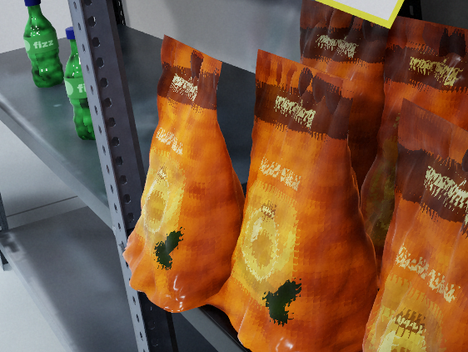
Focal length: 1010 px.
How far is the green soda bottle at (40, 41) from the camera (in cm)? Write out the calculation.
True size: about 5.9 cm
Endpoints: (25, 45), (57, 38)
Apparent size = sqrt((57 - 25)^2 + (45 - 38)^2) = 33 px
Depth = focal length * true size / apparent size = 1010 * 5.9 / 33 = 180.6 cm
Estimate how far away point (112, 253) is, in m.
2.062
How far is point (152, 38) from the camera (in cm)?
206.4
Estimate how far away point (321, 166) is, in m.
0.760
